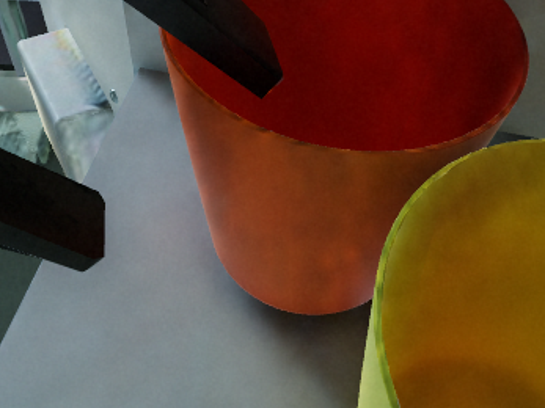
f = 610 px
1. Looking at this photo, what's the depth of the point at (321,305)?
A. 0.078 m
B. 0.161 m
C. 0.330 m
D. 0.679 m
B
2. What's the distance between the point at (228,3) and the point at (533,225)?
A. 0.075 m
B. 0.154 m
C. 0.313 m
A
3. Give me the range from the camera to the point at (228,3).
A. 0.114 m
B. 0.056 m
A
